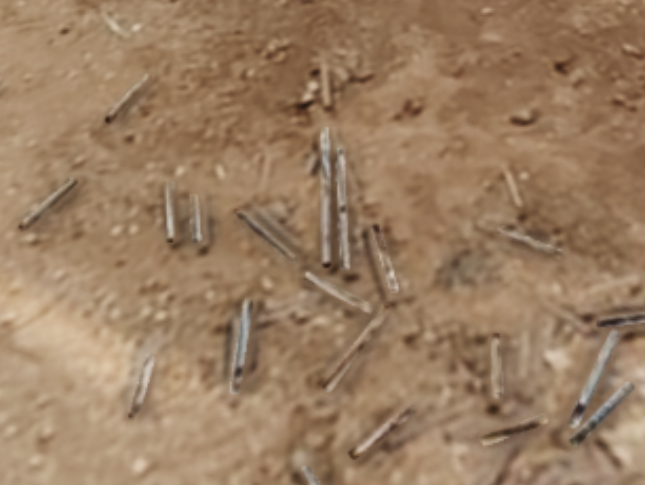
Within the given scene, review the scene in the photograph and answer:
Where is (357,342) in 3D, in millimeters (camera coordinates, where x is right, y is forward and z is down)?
(11, 284, 32)

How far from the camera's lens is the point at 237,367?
27.6 cm

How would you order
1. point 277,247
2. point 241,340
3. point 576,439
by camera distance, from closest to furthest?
point 576,439
point 241,340
point 277,247

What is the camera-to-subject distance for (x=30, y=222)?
0.318m

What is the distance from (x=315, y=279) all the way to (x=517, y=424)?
0.274ft

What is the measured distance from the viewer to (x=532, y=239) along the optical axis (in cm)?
31.7

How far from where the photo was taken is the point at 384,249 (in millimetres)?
313

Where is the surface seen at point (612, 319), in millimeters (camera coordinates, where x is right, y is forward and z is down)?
(96, 293, 26)

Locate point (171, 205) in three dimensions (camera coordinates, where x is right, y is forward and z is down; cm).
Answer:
(-5.6, 32.7, -1.4)

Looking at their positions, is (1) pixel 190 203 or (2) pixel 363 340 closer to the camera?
(2) pixel 363 340

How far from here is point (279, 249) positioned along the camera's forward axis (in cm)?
31.3

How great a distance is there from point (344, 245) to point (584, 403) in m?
0.097

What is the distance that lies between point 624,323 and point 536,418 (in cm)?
5.3

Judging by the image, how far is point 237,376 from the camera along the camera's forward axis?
0.274m

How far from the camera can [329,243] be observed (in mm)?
315

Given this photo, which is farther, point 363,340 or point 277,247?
point 277,247

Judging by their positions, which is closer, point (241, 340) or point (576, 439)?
point (576, 439)

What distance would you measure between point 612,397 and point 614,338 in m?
0.024

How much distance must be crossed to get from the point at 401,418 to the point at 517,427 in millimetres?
34

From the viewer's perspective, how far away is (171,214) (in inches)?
12.74

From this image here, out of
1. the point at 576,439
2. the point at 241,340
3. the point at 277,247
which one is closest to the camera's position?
the point at 576,439

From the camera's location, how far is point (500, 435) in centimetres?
26.1
